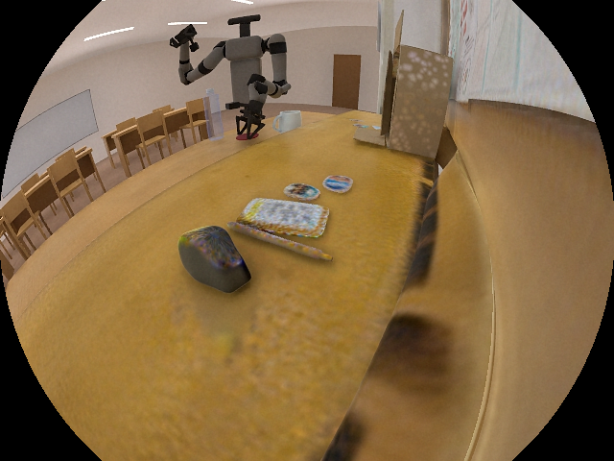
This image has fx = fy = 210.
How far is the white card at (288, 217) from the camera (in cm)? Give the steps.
Actual size ≈ 12.3 cm
Edges: (241, 211), (326, 223)
Apparent size = √((326 − 241)² + (223 − 211)²) = 86 px
Distance from the camera = focal length × actual size / apparent size = 210 × 12.3 / 86 = 30.0 cm
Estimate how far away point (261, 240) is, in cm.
25.8
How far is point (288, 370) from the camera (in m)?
0.14
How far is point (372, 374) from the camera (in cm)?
12.7
